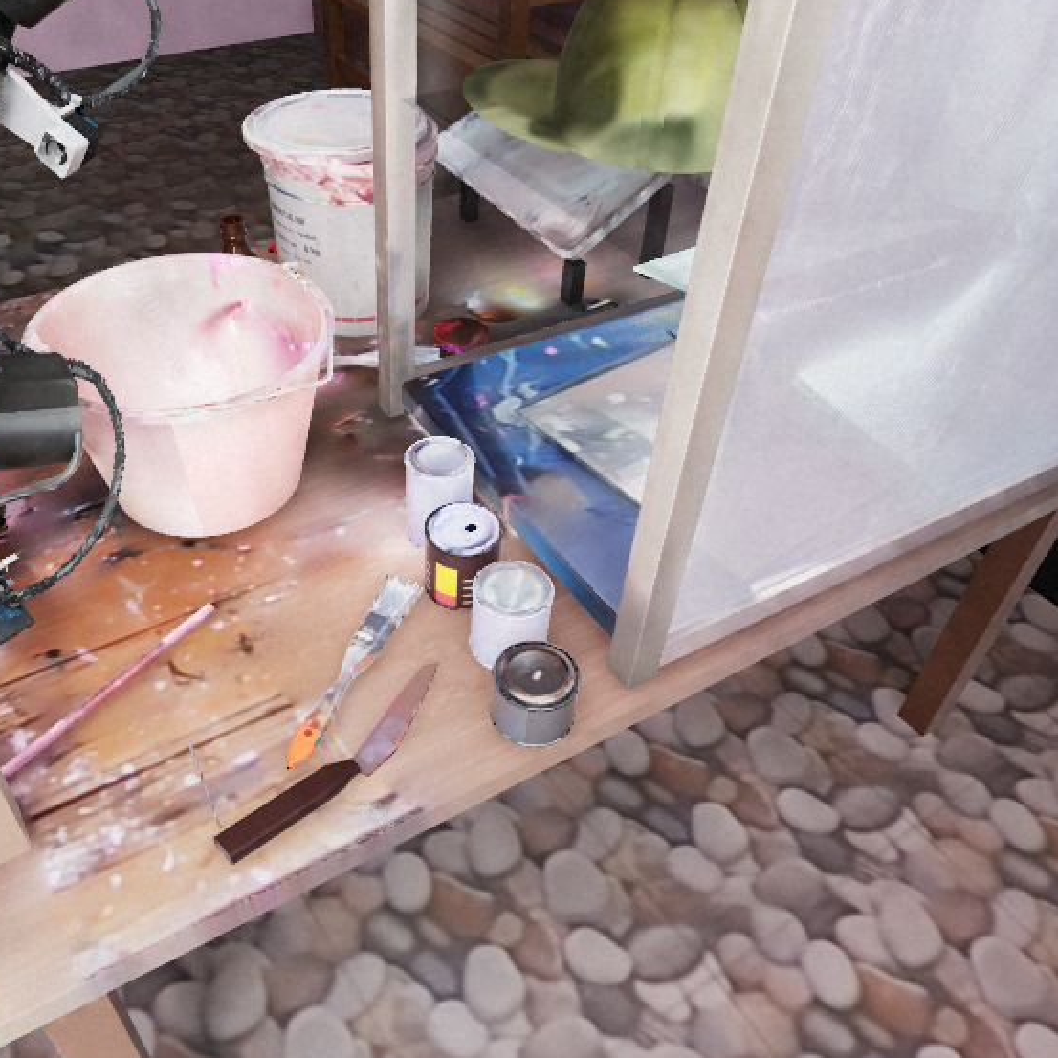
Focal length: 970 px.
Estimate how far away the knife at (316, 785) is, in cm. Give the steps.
True size ≈ 17.4 cm
Opposite edges: (227, 859), (424, 697)
Apparent size = √((424 − 227)² + (859 − 697)²) = 255 px
Depth = focal length × true size / apparent size = 970 × 17.4 / 255 = 66.2 cm
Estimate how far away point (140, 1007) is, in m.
1.223
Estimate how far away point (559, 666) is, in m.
0.669
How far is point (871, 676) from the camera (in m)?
1.622
